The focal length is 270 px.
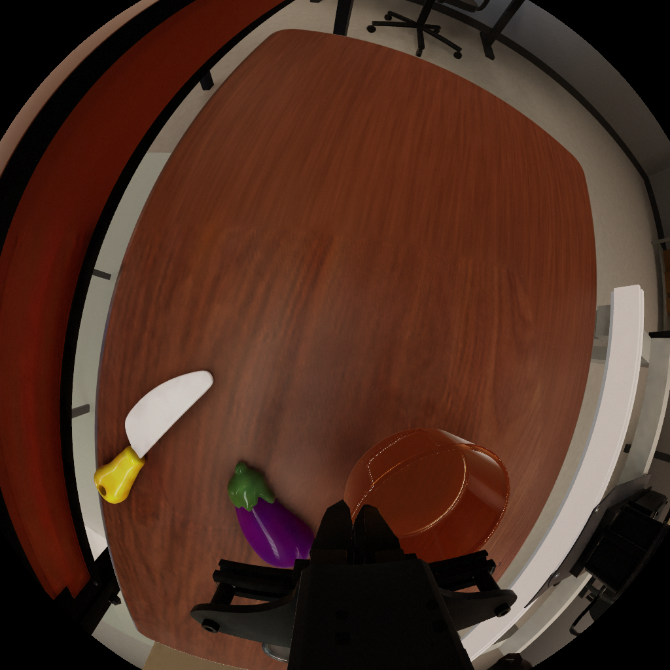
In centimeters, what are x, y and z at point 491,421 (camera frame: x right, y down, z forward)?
(10.6, 5.9, 15.4)

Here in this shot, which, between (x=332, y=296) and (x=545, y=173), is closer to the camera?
(x=332, y=296)

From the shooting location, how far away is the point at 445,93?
0.507ft

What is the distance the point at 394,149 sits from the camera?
0.15m

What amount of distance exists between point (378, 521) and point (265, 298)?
0.12 metres

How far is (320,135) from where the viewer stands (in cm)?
14.2

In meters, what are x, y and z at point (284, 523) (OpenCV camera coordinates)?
(-0.029, 0.109, 0.126)

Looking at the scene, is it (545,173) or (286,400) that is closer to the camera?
(286,400)

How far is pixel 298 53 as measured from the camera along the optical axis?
140mm

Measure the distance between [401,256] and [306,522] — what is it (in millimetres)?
174

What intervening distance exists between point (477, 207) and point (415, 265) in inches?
2.84

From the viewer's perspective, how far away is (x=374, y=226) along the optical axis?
145 mm

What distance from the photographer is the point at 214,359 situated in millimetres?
135

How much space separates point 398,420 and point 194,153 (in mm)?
216

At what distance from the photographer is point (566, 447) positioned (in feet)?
0.54

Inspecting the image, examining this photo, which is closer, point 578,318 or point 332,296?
point 332,296

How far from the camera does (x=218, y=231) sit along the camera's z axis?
0.443ft
